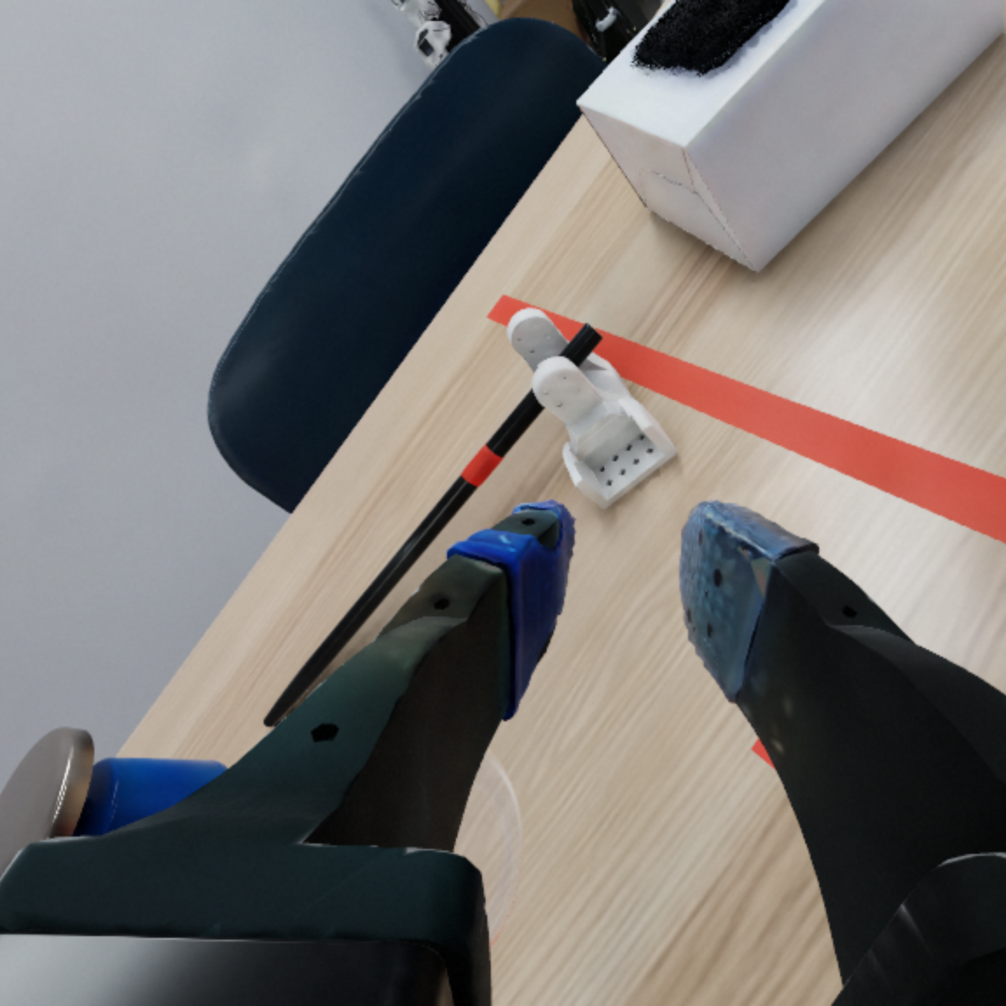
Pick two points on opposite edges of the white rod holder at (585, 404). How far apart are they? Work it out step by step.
Real span ~ 9.9 cm
Opposite edges: (511, 319), (638, 482)
Apparent span = sqrt((638 - 511)**2 + (482 - 319)**2) = 207 px
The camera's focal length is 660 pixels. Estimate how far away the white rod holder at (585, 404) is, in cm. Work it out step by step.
Depth = focal length * real span / apparent span = 660 * 9.9 / 207 = 31.6 cm
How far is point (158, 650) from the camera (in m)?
0.871
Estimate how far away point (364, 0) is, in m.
1.534
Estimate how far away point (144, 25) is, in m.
1.059
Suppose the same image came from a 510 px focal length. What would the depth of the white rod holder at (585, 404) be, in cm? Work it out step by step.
Depth = focal length * real span / apparent span = 510 * 9.9 / 207 = 24.4 cm
